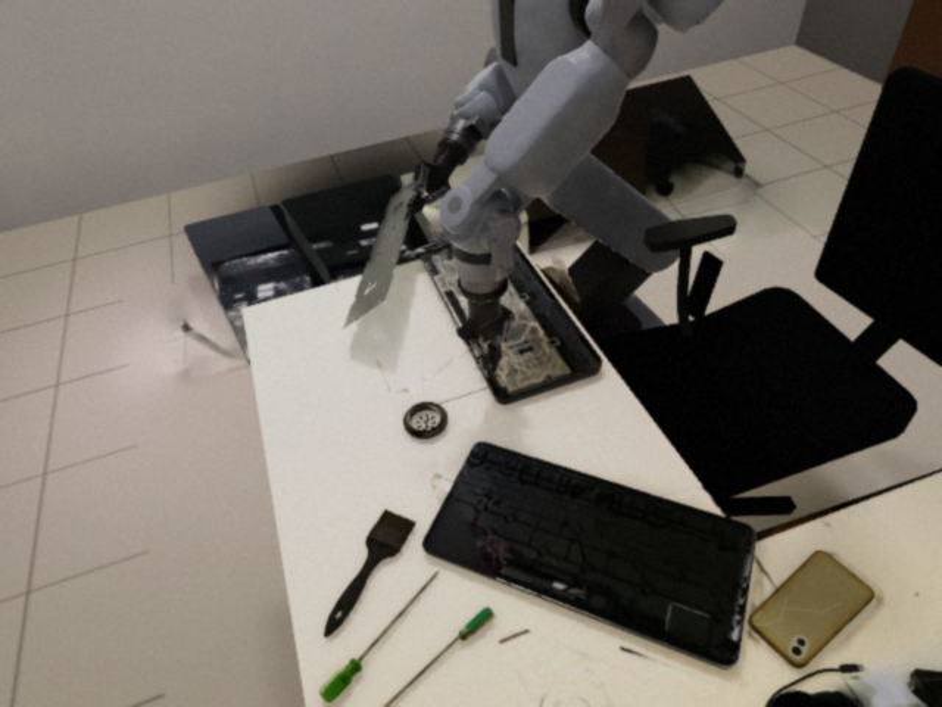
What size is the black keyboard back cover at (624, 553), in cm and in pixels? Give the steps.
Actual span ~ 41.6 cm
Edges: (452, 487), (747, 601)
Span in the image = sqrt((747 - 452)**2 + (601 - 487)**2) = 316 px
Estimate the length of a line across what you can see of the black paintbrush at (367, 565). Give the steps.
Actual span ~ 18.2 cm
Edges: (323, 632), (401, 515)
Span in the image = sqrt((401 - 323)**2 + (632 - 515)**2) = 141 px
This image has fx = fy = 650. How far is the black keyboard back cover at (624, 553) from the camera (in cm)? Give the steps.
Depth = focal length * actual span / span in the image = 650 * 41.6 / 316 = 85.6 cm
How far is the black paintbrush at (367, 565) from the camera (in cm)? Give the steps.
Depth = focal length * actual span / span in the image = 650 * 18.2 / 141 = 83.9 cm
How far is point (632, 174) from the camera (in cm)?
271.0
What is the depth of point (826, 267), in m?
1.496
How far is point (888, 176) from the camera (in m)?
1.280
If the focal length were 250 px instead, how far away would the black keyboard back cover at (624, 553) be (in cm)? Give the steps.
Depth = focal length * actual span / span in the image = 250 * 41.6 / 316 = 32.9 cm
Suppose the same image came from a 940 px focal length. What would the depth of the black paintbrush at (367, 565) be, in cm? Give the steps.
Depth = focal length * actual span / span in the image = 940 * 18.2 / 141 = 121.3 cm
